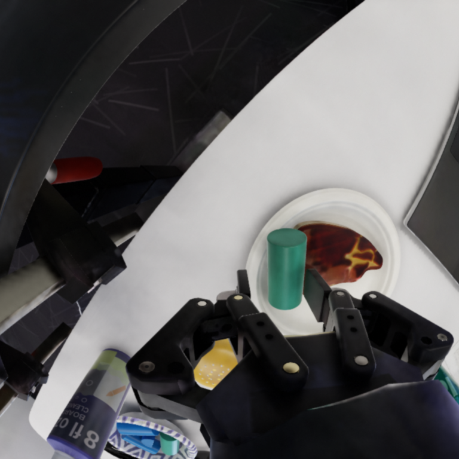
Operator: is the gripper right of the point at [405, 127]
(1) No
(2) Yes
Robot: (1) No
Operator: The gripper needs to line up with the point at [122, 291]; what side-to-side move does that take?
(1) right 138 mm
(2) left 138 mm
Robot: (2) left 138 mm
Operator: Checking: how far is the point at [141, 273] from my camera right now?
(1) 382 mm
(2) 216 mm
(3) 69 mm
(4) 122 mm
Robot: (2) 216 mm
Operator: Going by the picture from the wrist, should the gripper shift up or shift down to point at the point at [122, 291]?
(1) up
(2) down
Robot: (2) down
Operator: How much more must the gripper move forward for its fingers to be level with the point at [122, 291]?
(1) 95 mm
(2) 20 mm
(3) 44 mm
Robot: (3) 44 mm
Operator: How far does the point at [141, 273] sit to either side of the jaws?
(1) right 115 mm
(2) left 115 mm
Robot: (2) left 115 mm
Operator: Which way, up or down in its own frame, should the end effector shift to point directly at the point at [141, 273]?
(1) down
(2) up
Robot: (1) down
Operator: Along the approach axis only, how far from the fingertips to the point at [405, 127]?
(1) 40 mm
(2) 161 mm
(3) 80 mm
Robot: (1) 40 mm
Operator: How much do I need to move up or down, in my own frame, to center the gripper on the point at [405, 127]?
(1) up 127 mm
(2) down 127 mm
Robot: (1) up 127 mm
